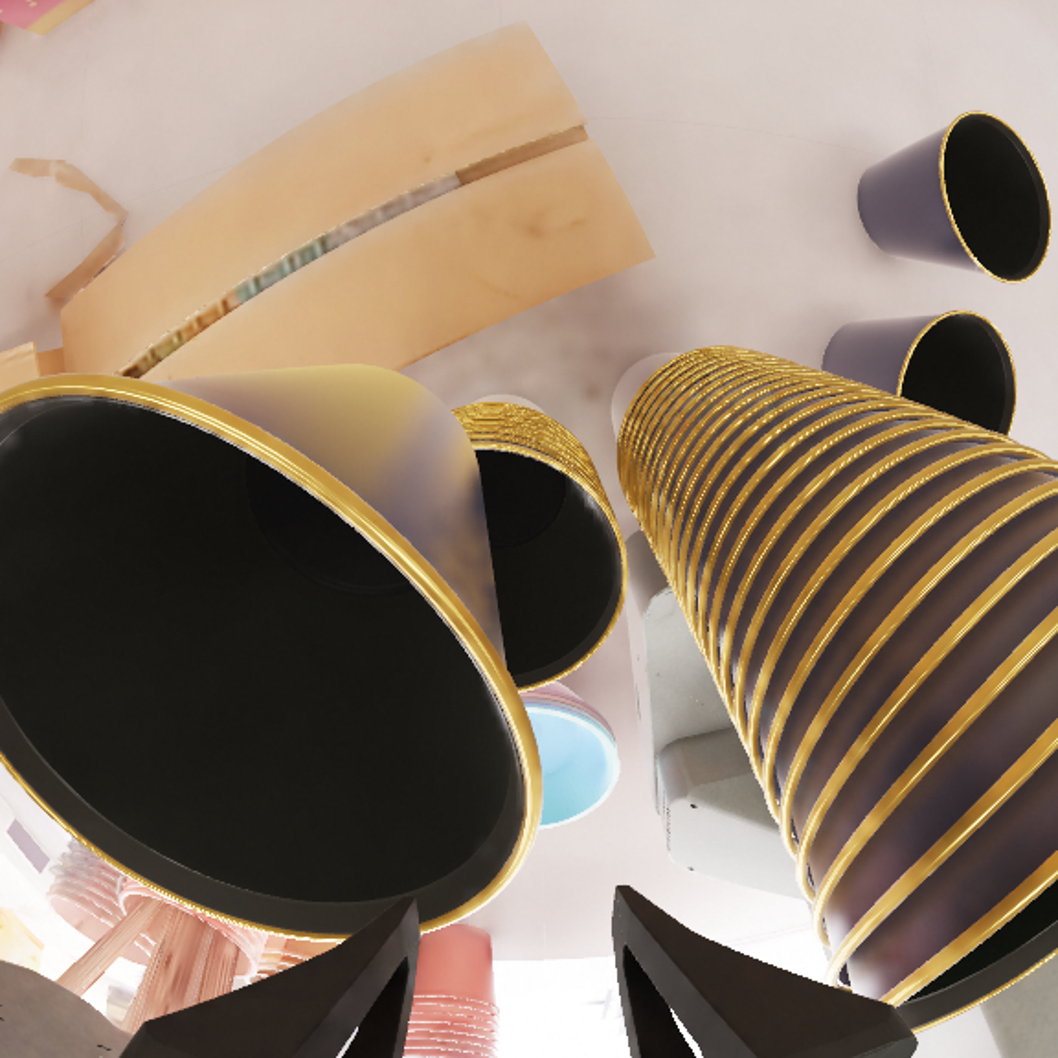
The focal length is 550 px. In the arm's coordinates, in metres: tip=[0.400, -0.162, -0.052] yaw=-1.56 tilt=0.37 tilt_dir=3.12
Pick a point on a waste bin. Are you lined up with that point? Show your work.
Waste bin: pixel (300, 555)
Where the gripper would land: (517, 769)
Error right in the image ≈ -0.173 m
Error up in the image ≈ -0.061 m (measured parallel to the ground, though from here the point appears above the landing spot)
Image right, in the arm's axes = (cos(yaw), sin(yaw)) = (cos(-1.56), sin(-1.56)) = (0.011, -1.000)
Image up, in the arm's axes = (-sin(yaw), cos(yaw)) = (1.000, 0.011)
Move = error right · image right + error up · image up = -0.173 · (0.011, -1.000) + (-0.061) · (1.000, 0.011) = (-0.063, 0.172) m
New position = tip + move = (0.400, -0.162) + (-0.063, 0.172) = (0.337, 0.010) m
Length of the move = √((-0.063)² + 0.172²) = 0.183 m
Lined up (within 0.02 m)? 0.183 ≥ 0.02, so no
